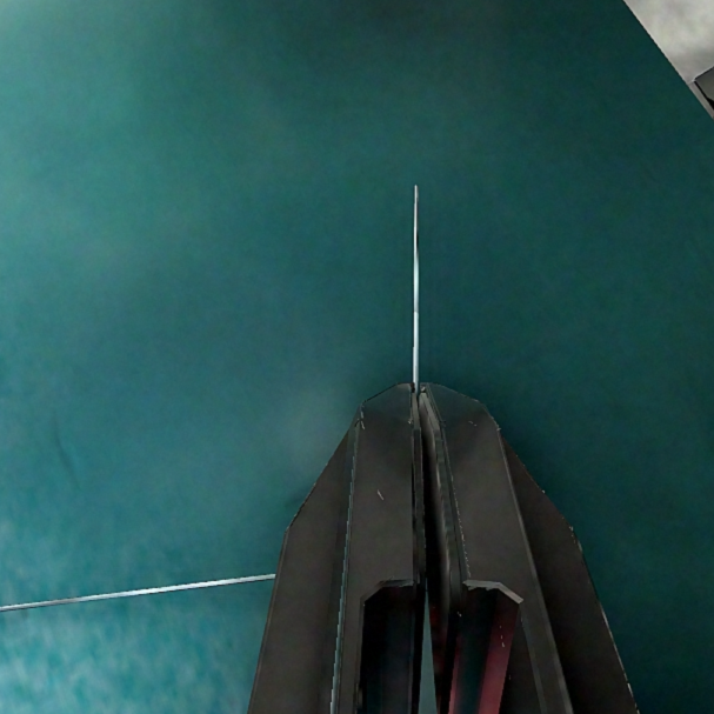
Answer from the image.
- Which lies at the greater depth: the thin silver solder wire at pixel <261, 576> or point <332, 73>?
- point <332, 73>
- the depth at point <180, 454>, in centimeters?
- about 11.3 cm
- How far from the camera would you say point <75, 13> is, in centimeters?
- about 13.9 cm
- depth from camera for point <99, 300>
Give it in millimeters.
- about 122 mm
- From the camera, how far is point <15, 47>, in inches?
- about 5.4 in
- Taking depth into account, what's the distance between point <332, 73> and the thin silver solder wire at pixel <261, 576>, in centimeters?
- about 10.6 cm
